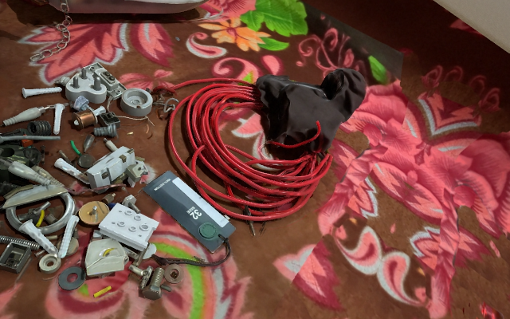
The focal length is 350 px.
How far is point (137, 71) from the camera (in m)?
0.517
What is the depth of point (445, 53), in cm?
62.3
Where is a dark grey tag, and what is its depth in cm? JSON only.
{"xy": [170, 196], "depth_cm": 39.6}
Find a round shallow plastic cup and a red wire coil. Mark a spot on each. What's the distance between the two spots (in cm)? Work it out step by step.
Round shallow plastic cup: at (142, 104), depth ≈ 45.3 cm
Red wire coil: at (211, 154), depth ≈ 44.0 cm
Gap across the image ≈ 11.2 cm
Depth gap = 45.3 − 44.0 = 1.3 cm
Total distance = √(gap across the image² + depth gap²) = √(11.2² + 1.3²) = 11.3 cm
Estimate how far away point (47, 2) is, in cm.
47.1
